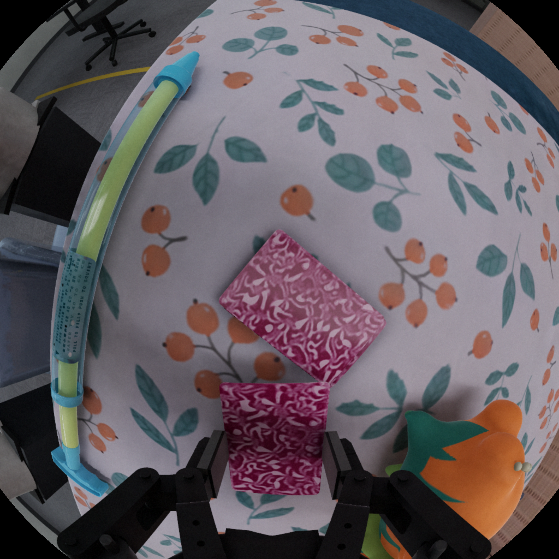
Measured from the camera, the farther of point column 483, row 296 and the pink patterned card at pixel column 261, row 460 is point column 483, row 296.
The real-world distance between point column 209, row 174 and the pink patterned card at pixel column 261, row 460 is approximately 0.187 meters.
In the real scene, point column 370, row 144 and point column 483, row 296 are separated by 0.152 meters, point to point.
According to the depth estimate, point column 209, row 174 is 0.150 meters from the camera.
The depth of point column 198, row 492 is 0.063 meters.
